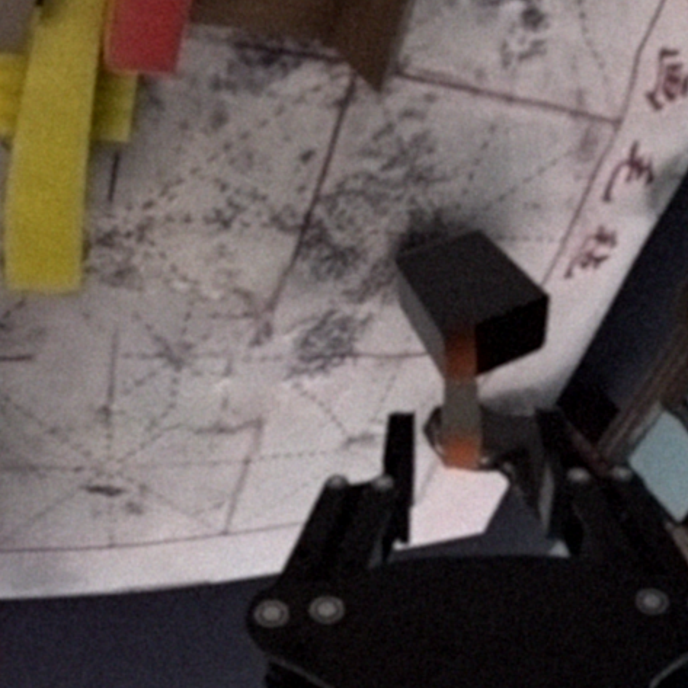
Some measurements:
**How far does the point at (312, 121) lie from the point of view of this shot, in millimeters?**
Approx. 177 mm.

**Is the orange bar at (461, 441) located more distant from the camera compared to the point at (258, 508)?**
No.

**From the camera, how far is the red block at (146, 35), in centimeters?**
Approx. 9.8 cm.

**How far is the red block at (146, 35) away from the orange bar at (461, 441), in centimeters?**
Approx. 12.1 cm.

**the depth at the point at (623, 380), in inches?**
Approx. 13.6 in.

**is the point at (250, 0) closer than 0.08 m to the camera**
No.

